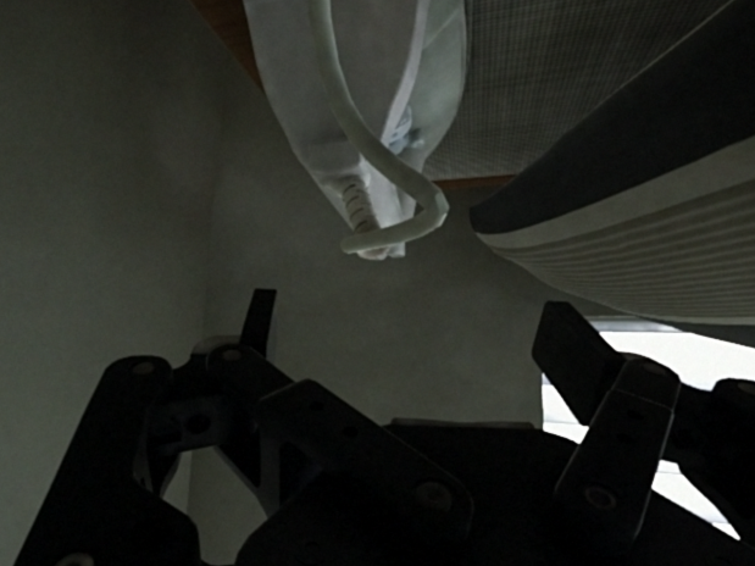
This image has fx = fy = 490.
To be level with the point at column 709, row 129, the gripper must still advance 0.06 metres.
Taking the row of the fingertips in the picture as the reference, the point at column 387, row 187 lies above it.
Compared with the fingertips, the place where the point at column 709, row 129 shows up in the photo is higher.
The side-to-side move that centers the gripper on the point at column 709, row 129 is 0.13 metres to the right.
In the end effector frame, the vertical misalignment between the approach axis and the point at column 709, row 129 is 0.05 metres up.
